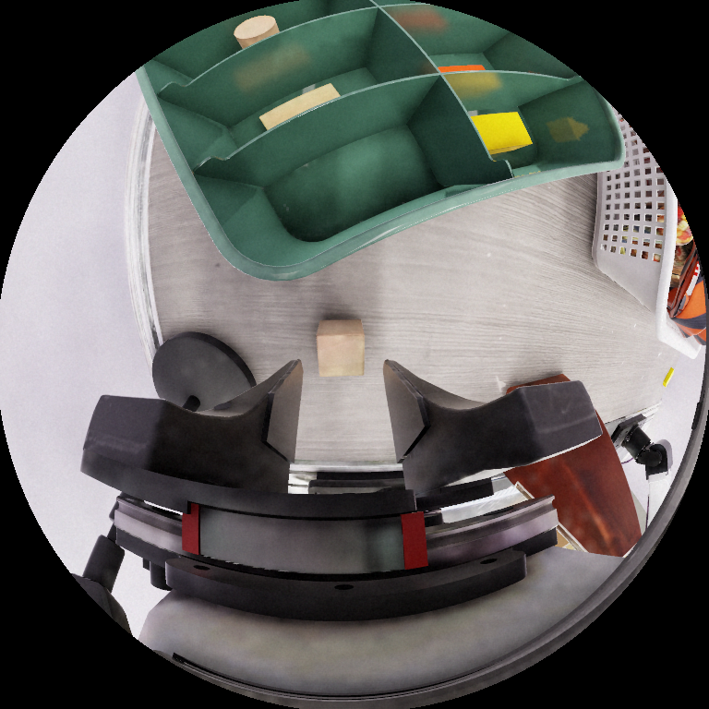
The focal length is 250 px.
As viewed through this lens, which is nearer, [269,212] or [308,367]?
[269,212]

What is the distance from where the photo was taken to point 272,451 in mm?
90

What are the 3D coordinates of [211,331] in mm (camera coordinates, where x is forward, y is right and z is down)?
(175, -114, -18)

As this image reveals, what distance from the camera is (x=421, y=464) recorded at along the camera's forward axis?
8.7cm

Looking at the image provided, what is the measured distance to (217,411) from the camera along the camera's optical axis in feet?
0.223

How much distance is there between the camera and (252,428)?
7.1 centimetres

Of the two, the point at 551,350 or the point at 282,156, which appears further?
the point at 551,350

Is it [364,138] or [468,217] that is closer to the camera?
[364,138]

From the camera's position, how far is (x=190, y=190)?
0.202ft

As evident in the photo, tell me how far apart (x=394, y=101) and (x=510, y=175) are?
0.068 meters

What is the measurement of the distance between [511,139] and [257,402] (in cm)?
20.5

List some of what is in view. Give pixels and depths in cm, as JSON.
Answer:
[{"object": "wooden cube", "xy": [349, 337], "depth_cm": 15.0}]

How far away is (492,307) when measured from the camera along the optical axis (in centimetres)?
17.7

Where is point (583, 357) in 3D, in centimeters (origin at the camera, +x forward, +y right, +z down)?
(20.6, 27.6, 0.4)

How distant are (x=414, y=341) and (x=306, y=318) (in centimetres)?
8.4

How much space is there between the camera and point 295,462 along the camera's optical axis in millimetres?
253

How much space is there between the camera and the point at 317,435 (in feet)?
0.748

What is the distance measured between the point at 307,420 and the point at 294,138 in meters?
0.212
